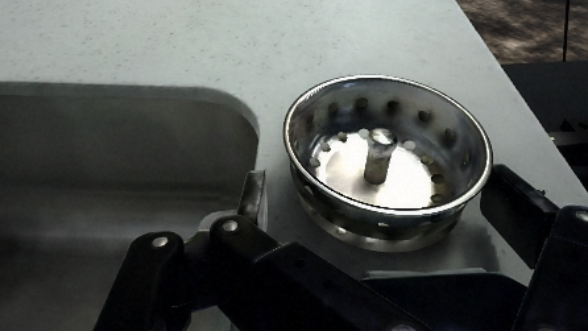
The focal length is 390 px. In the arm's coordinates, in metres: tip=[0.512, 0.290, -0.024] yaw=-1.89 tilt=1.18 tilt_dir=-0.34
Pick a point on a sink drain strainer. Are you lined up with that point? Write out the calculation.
Sink drain strainer: at (347, 164)
Going straight down, the gripper lands at: (366, 182)
Error right in the picture ≈ -0.007 m
Error up in the picture ≈ 0.010 m
Picture right, in the arm's axes = (cos(yaw), sin(yaw)) = (cos(-1.89), sin(-1.89)) = (-0.314, -0.949)
Picture up, in the arm's axes = (-sin(yaw), cos(yaw)) = (0.949, -0.314)
Move = error right × picture right + error up × picture up = -0.007 × (-0.314, -0.949) + 0.010 × (0.949, -0.314) = (0.012, 0.004) m
Target = tip + move = (0.512, 0.290) + (0.012, 0.004) = (0.524, 0.294) m
Length of the move = √(0.012² + 0.004²) = 0.013 m
Lined up (within 0.02 m)? 0.013 < 0.02, so yes
